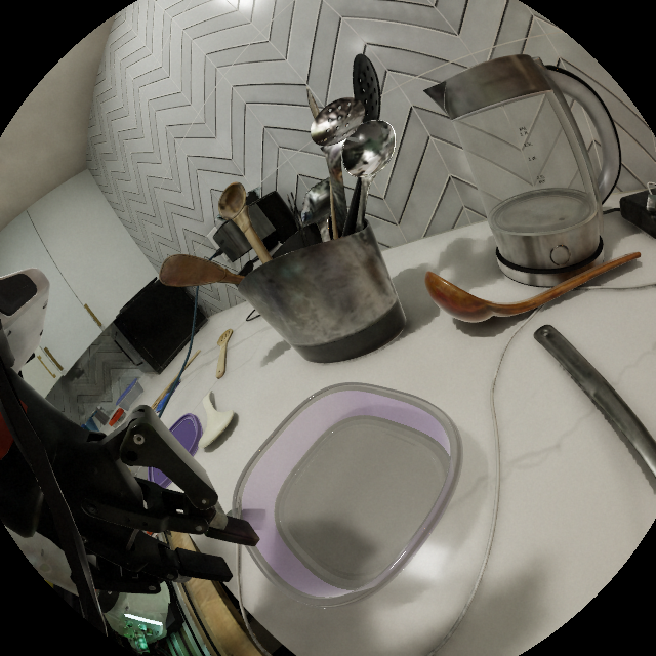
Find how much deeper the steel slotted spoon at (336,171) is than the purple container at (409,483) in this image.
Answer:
Just about 77 mm.
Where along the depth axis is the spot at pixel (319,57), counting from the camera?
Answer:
Estimated at 305 mm.
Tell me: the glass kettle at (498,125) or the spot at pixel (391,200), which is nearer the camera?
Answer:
The glass kettle at (498,125) is the nearer one.
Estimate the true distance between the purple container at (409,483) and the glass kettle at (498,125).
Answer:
~309 mm
